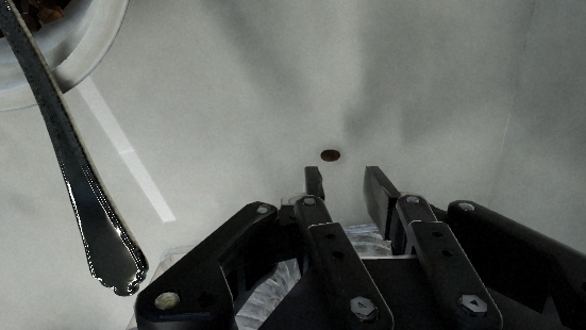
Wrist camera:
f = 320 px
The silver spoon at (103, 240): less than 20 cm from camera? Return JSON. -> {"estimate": true}
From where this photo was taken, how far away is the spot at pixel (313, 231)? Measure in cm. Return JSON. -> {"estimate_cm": 9.9}
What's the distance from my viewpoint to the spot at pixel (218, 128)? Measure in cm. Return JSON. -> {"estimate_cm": 18.8}
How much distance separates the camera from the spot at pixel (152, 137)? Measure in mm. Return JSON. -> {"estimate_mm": 192}
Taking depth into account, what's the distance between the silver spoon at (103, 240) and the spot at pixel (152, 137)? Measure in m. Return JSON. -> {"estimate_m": 0.085}
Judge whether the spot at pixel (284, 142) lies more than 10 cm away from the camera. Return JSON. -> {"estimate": true}
